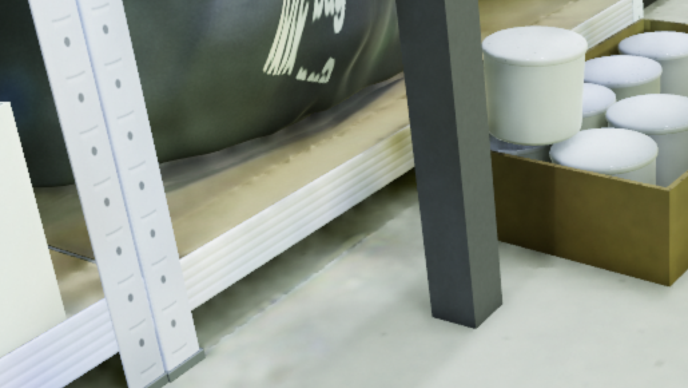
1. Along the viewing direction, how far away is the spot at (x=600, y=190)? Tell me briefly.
80 cm from the camera.
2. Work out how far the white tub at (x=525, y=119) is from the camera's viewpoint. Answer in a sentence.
I'd say 85 cm.
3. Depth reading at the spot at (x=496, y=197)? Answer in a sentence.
That's 89 cm.
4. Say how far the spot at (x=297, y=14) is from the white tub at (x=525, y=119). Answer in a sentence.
That's roughly 22 cm.
